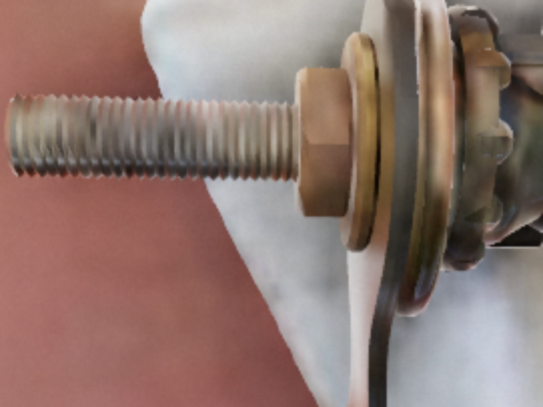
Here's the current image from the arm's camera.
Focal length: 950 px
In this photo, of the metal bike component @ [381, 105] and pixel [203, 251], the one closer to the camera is the metal bike component @ [381, 105].
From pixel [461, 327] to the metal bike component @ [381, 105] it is 6.0 cm.
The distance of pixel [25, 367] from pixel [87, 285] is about 2.1 cm.
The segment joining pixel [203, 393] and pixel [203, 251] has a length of 2.8 cm.
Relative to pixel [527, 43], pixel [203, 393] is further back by 5.7 cm.
